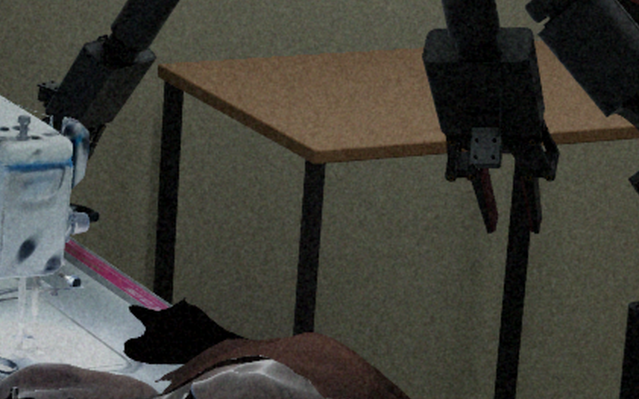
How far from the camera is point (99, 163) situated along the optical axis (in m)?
4.992

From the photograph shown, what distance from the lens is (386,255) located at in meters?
5.278

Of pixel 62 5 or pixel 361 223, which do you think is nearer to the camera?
pixel 62 5

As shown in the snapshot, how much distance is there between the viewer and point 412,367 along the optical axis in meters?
5.360

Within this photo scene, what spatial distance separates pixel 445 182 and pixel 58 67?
0.697 m

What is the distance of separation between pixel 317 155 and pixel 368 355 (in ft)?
2.672

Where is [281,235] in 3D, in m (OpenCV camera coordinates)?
(-0.057, 0.054, 5.177)

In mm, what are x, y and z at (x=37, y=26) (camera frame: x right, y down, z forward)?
(-398, -244, 4882)

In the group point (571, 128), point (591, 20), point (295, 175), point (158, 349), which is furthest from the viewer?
point (295, 175)

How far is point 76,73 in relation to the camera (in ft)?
12.004

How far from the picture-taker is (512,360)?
17.580 feet

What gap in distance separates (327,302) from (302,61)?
0.426 metres

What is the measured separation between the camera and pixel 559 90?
4960mm

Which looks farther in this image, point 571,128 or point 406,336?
point 406,336

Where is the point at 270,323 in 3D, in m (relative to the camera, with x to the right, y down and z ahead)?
(-0.073, 0.187, 5.211)

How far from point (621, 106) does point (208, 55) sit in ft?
6.946

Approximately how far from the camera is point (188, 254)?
5.107 m

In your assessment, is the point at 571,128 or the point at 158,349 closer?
the point at 158,349

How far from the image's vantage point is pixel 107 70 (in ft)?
11.942

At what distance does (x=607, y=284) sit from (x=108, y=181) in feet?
3.024

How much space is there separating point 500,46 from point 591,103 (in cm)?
184.8

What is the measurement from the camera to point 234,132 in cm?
508.7

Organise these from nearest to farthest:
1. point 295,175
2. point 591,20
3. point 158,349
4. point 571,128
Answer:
point 591,20 → point 158,349 → point 571,128 → point 295,175
